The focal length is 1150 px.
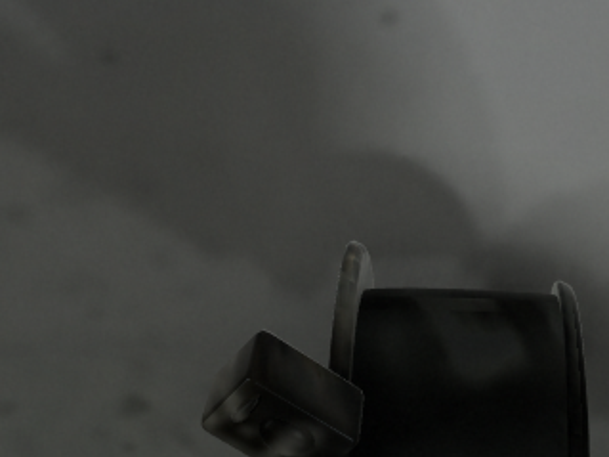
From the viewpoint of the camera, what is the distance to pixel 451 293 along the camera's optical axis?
104 millimetres

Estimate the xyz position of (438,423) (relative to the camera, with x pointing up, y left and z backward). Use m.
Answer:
(-0.016, -0.011, -0.094)

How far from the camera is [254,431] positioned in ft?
0.295

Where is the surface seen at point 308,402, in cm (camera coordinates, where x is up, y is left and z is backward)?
(-1.3, 0.0, -8.9)

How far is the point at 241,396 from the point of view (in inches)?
3.46

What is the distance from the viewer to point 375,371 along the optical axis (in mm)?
96

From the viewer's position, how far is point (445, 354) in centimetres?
9.6

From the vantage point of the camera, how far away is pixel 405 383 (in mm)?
95

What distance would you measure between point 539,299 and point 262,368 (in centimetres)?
2.8

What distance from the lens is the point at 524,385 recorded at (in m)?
0.094

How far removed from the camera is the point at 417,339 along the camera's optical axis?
3.84 inches

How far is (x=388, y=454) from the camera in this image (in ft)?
0.309

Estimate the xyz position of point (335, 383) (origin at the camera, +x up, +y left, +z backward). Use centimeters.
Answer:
(-1.2, -0.3, -9.2)
